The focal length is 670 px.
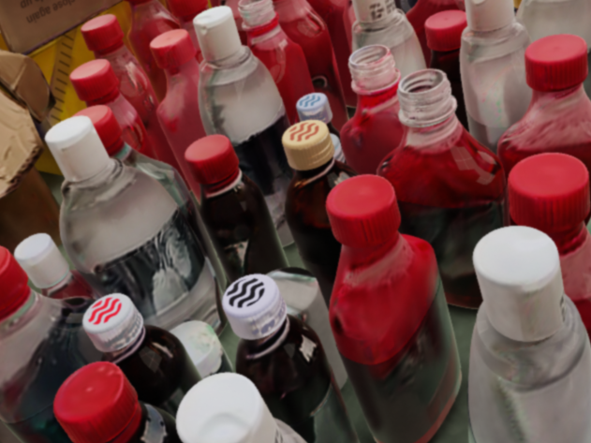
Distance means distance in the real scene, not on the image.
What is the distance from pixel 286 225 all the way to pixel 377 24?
0.539ft

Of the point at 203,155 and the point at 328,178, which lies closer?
the point at 328,178

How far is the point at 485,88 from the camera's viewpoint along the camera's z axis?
388mm

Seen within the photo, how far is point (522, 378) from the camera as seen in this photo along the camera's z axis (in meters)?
0.22

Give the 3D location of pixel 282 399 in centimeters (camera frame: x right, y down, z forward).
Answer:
(-0.6, 8.0, 30.3)

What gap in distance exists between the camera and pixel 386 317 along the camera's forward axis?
301 mm

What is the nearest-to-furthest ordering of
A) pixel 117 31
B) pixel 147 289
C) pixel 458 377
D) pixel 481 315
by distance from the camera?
pixel 481 315 < pixel 458 377 < pixel 147 289 < pixel 117 31

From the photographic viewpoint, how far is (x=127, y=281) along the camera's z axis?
40.2cm

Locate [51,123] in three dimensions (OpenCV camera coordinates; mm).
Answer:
(-239, -97, 661)

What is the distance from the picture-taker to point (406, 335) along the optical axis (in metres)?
0.31

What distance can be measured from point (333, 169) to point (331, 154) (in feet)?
0.04

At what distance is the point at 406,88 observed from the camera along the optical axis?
1.187ft

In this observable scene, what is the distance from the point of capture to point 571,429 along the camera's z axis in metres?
0.22

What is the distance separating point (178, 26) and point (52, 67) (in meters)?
0.13

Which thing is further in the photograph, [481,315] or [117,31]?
[117,31]

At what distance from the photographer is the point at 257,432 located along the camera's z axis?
0.19 m

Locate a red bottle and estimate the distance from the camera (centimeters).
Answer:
(395,283), 30.0 centimeters
